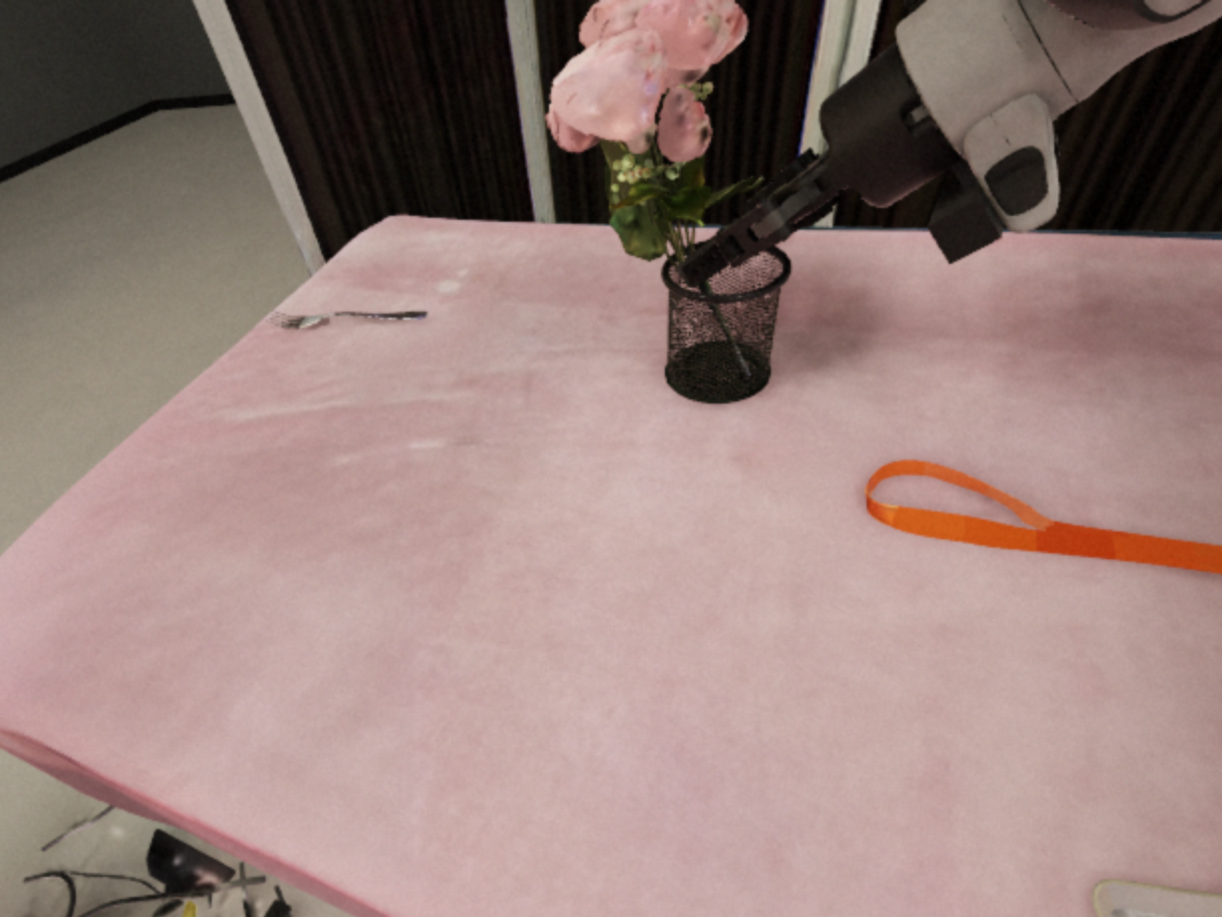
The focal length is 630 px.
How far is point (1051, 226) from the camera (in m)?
0.81
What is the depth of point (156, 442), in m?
0.59
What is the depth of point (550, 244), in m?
0.73
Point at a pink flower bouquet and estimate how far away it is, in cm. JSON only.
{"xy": [619, 90], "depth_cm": 35.2}
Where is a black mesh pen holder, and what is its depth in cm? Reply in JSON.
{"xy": [717, 386], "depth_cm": 50.8}
